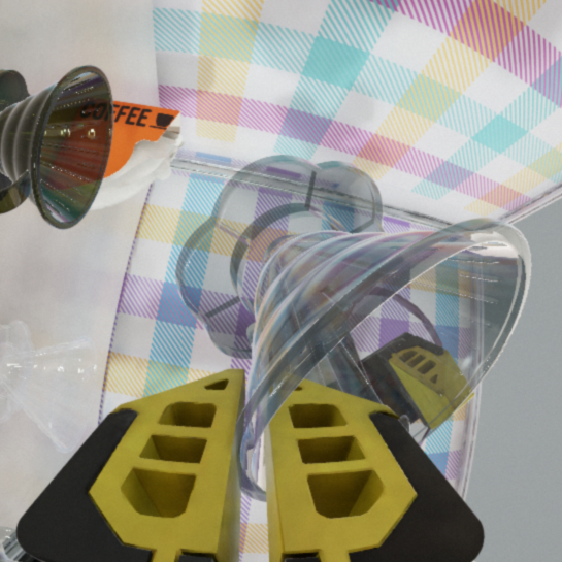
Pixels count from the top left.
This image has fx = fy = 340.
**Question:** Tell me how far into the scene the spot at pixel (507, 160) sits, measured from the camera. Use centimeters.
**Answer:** Approximately 58 cm.

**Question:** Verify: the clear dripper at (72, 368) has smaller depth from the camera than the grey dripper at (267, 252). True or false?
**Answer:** False.

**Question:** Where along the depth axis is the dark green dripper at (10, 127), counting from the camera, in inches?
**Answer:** 5 in from the camera.

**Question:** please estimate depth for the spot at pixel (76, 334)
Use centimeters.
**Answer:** Its depth is about 42 cm.

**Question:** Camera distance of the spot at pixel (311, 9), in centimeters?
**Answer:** It's 36 cm away.

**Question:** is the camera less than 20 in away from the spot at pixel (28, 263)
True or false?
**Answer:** True.

